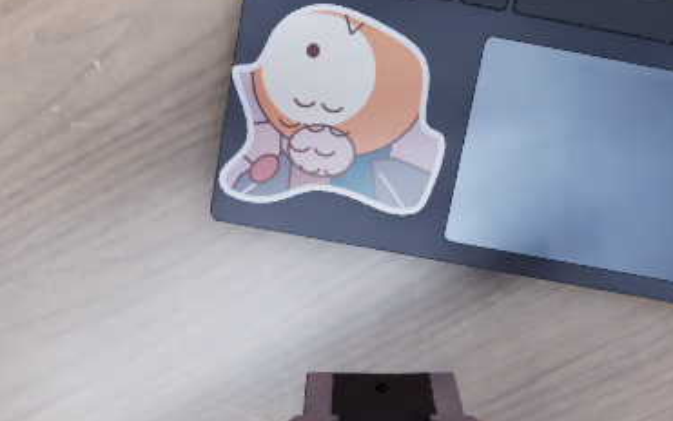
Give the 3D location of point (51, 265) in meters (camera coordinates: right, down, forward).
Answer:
(-0.107, 0.021, 0.302)

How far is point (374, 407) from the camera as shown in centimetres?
14.3

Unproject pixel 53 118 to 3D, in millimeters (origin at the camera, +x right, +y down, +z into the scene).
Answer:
(-104, -33, 293)

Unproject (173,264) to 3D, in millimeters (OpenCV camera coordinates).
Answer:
(-62, 20, 302)

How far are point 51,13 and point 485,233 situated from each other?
0.574ft

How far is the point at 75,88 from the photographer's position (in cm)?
29.2

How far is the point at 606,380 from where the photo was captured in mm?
308

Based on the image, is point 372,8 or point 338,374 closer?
point 338,374

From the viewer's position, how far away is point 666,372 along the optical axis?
30.8cm

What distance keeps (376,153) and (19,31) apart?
0.136 metres

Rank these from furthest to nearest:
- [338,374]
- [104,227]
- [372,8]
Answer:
1. [104,227]
2. [372,8]
3. [338,374]

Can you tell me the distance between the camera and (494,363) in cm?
30.7

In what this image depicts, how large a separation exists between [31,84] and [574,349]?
0.742ft

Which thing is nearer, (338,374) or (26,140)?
(338,374)

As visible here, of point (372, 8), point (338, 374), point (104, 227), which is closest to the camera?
point (338, 374)

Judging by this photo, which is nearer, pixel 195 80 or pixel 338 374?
pixel 338 374

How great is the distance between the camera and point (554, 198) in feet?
0.945

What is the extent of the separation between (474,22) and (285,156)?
8.1 cm

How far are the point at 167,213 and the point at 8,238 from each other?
0.061 metres

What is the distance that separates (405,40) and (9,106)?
145 millimetres

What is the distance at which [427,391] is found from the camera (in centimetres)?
14.8

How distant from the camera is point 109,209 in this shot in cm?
29.9

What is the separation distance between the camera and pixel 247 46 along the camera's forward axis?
280 mm
